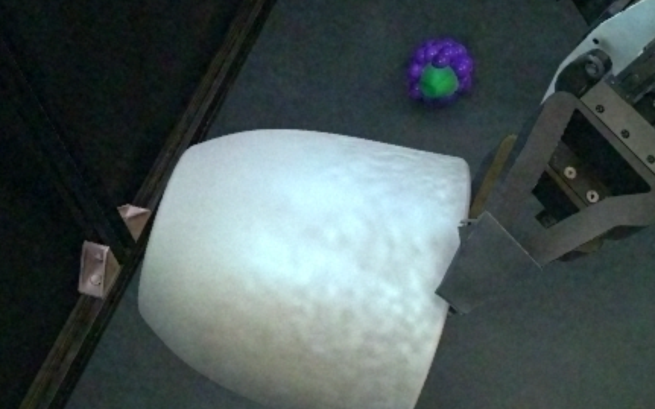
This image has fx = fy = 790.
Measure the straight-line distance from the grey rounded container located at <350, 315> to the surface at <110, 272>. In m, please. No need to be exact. 0.32 m
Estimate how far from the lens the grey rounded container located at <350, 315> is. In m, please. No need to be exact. 0.27 m
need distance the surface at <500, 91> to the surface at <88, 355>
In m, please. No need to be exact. 0.38 m
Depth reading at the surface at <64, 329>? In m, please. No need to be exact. 0.53 m
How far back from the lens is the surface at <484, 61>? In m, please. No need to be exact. 0.66 m
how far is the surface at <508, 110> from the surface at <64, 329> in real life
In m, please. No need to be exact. 0.38 m
